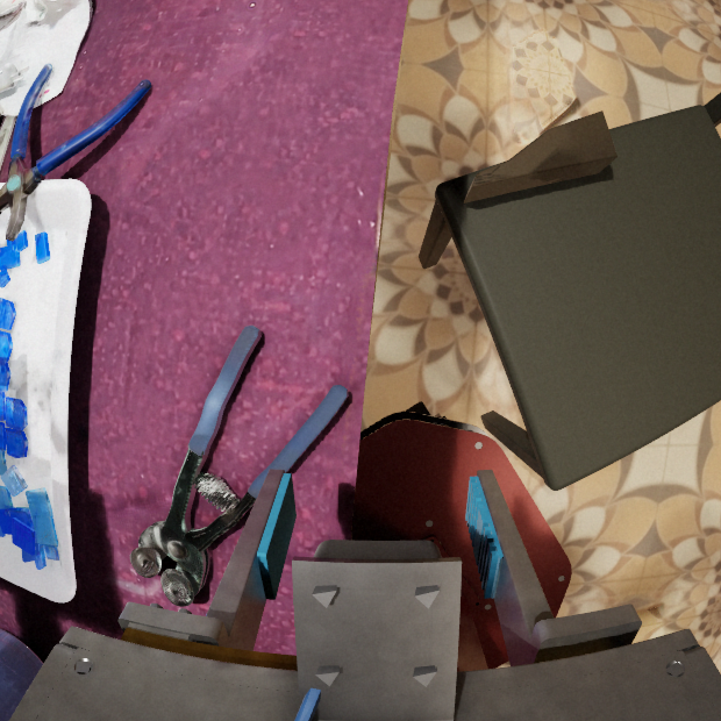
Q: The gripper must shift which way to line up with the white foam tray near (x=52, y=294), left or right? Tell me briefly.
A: Left, as far as I can tell.
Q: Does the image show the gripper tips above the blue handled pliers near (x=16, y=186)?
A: No.
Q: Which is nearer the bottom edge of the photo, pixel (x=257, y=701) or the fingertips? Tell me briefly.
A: Pixel (x=257, y=701) is closer to the bottom edge than the fingertips.
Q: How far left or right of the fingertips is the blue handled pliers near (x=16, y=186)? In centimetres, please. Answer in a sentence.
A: My estimate is 23.3 cm to the left.
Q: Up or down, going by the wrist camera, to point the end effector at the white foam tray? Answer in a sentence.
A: Move the hand up.
